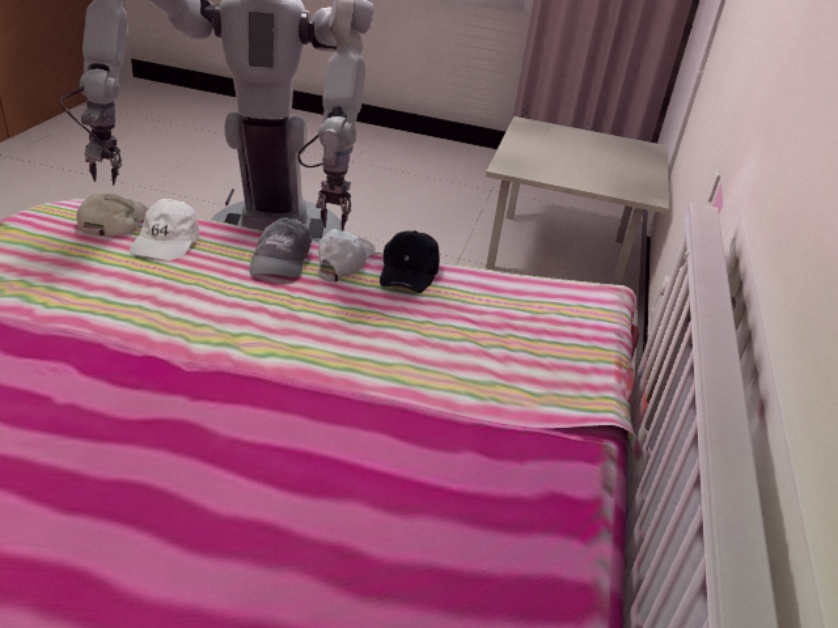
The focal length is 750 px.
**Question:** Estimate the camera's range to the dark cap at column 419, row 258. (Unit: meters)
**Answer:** 2.24

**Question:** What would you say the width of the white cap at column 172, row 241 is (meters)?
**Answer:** 0.16

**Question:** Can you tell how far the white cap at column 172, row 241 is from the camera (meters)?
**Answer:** 2.29

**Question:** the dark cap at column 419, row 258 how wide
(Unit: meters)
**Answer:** 0.18

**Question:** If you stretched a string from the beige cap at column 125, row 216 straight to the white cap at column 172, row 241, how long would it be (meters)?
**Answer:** 0.18

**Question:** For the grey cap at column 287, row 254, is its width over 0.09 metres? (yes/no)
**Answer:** yes

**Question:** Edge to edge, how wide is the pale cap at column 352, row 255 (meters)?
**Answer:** 0.15

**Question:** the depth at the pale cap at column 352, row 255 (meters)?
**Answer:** 2.25

